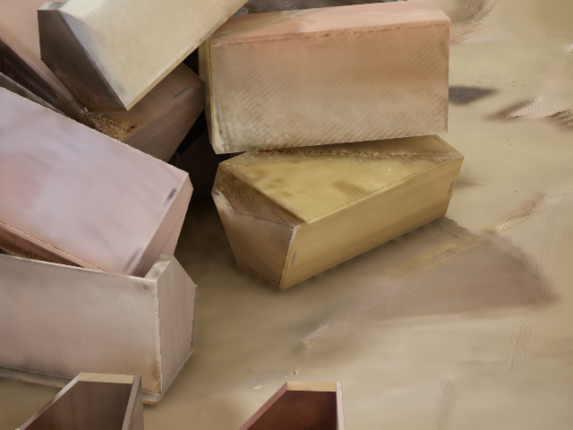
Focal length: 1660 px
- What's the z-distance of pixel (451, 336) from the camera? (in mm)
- ~786 millimeters
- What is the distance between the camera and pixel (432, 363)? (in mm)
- ~766 millimeters
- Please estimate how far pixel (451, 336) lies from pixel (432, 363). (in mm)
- ~26 millimeters
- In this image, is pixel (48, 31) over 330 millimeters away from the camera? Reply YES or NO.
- YES
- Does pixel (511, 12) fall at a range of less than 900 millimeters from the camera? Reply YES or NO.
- NO
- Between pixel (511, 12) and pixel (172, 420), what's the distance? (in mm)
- ~538 millimeters
